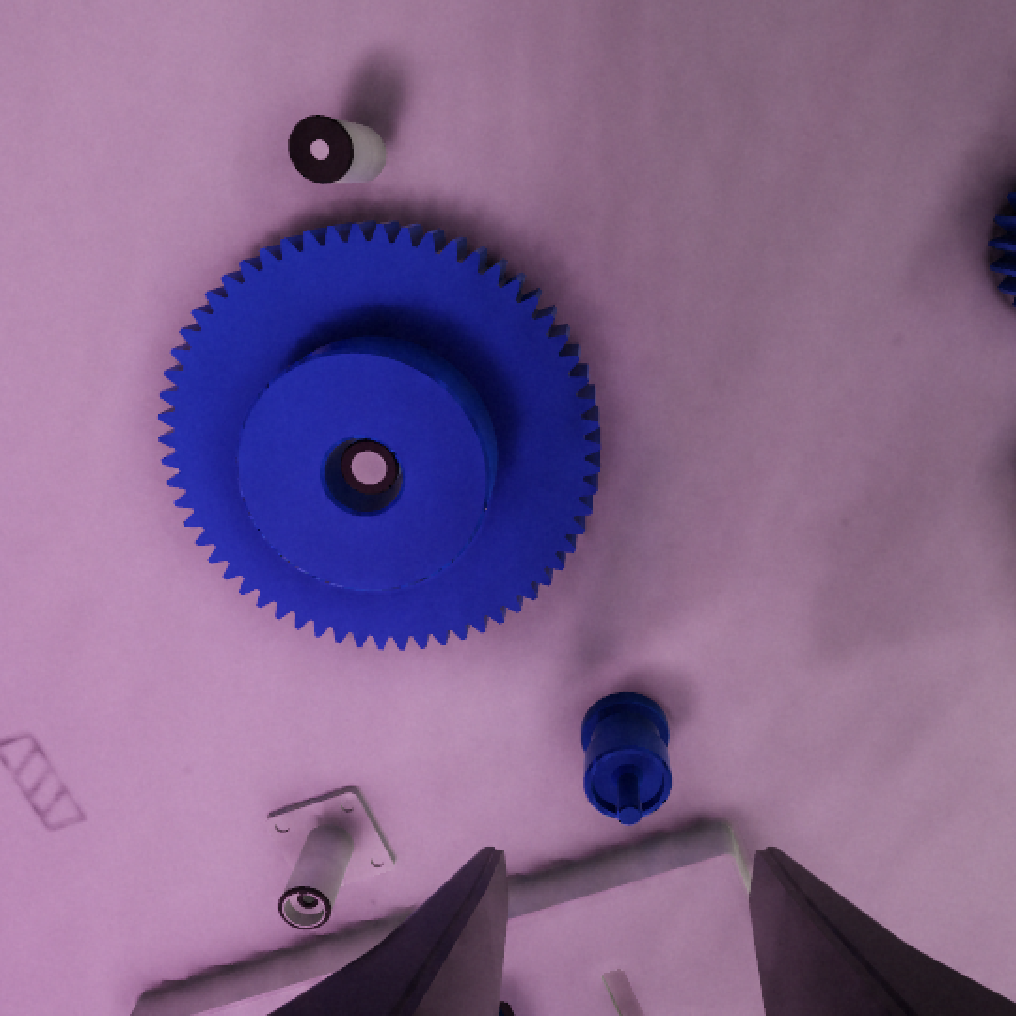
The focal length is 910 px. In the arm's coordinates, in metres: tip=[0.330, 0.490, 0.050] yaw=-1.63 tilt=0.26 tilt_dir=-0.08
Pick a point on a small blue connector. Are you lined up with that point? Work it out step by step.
Small blue connector: at (621, 768)
Where the gripper would land: (624, 760)
Gap right in the image ~ -0.001 m
Gap up in the image ~ -0.001 m
Image right, in the arm's axes = (cos(yaw), sin(yaw)) = (cos(-1.63), sin(-1.63)) = (-0.059, -0.998)
Image up, in the arm's axes = (-sin(yaw), cos(yaw)) = (0.998, -0.059)
Move = gap right * image right + gap up * image up = -0.001 * (-0.059, -0.998) + (-0.001) * (0.998, -0.059) = (-0.001, 0.001) m
Target = tip + move = (0.330, 0.490) + (-0.001, 0.001) = (0.329, 0.491) m
Length of the move = sqrt((-0.001)**2 + 0.001**2) = 0.001 m
Lined up (within 0.02 m)? 0.001 < 0.02, so yes
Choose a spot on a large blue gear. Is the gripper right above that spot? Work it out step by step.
Large blue gear: at (254, 420)
Where the gripper would land: (624, 760)
Gap right in the image ~ -0.048 m
Gap up in the image ~ 0.056 m
Image right, in the arm's axes = (cos(yaw), sin(yaw)) = (cos(-1.63), sin(-1.63)) = (-0.059, -0.998)
Image up, in the arm's axes = (-sin(yaw), cos(yaw)) = (0.998, -0.059)
Move = gap right * image right + gap up * image up = -0.048 * (-0.059, -0.998) + 0.056 * (0.998, -0.059) = (0.059, 0.045) m
Target = tip + move = (0.330, 0.490) + (0.059, 0.045) = (0.389, 0.535) m
Length of the move = sqrt(0.059**2 + 0.045**2) = 0.074 m
Lined up (within 0.02 m)? 0.074 >= 0.02, so no
